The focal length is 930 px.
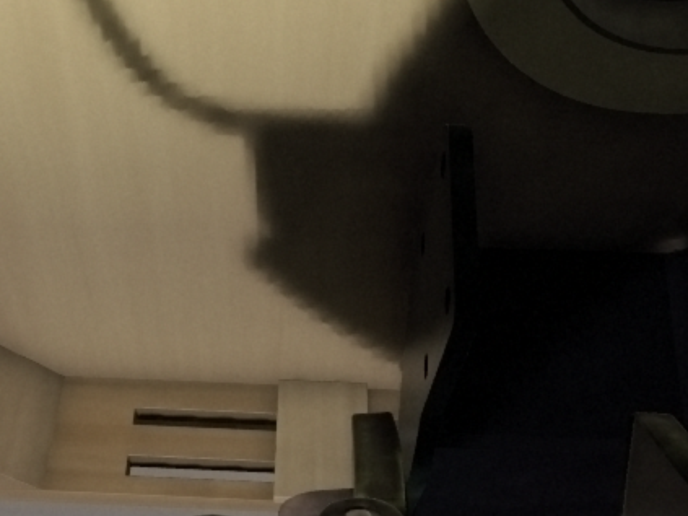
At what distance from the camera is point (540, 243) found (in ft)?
0.970

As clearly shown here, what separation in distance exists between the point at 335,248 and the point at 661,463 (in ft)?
0.521

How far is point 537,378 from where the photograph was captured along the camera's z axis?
27.3cm

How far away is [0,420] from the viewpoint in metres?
0.316

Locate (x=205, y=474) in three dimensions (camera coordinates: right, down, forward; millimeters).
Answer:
(-63, 98, 408)

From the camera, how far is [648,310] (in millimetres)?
286

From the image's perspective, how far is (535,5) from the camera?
0.212 meters

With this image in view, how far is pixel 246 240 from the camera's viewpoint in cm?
29.3

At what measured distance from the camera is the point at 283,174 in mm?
273

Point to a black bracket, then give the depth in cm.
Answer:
(482, 380), 27.2 cm

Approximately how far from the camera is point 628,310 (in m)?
0.286

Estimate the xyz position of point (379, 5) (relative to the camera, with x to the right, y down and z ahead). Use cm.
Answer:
(0.8, -5.9, 23.4)
